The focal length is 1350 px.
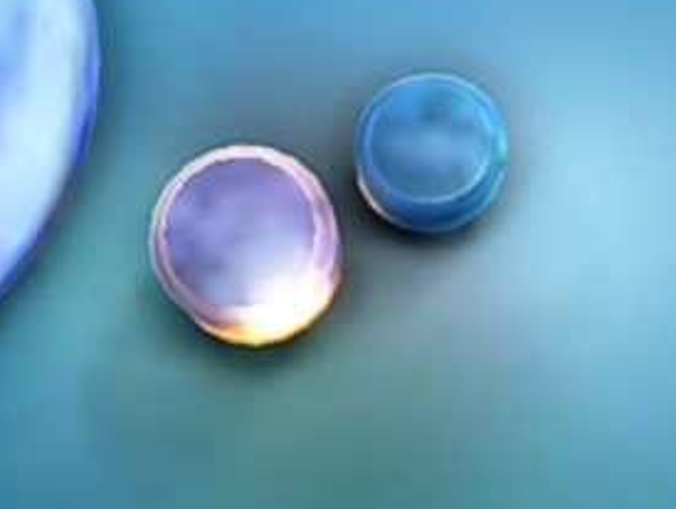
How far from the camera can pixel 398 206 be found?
0.756 feet

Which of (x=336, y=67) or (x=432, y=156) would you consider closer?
(x=432, y=156)

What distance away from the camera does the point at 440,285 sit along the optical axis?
0.787ft

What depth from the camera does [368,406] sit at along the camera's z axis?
0.24 m

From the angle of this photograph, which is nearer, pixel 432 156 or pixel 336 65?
pixel 432 156

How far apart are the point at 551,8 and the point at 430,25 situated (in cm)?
2.2

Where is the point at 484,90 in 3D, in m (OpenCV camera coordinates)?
(0.026, -0.029, 0.247)

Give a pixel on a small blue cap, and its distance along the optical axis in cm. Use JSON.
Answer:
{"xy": [440, 122], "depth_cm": 23.1}

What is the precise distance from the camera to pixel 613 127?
244 millimetres

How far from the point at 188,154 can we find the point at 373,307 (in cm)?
4.5

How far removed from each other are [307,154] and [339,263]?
25 millimetres

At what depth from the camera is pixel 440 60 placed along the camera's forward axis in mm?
249

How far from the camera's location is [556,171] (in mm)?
243

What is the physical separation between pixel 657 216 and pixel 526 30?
1.61 inches

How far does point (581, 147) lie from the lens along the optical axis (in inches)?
9.58

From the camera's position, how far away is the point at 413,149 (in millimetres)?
230

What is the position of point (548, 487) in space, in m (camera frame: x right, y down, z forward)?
(0.036, 0.040, 0.231)
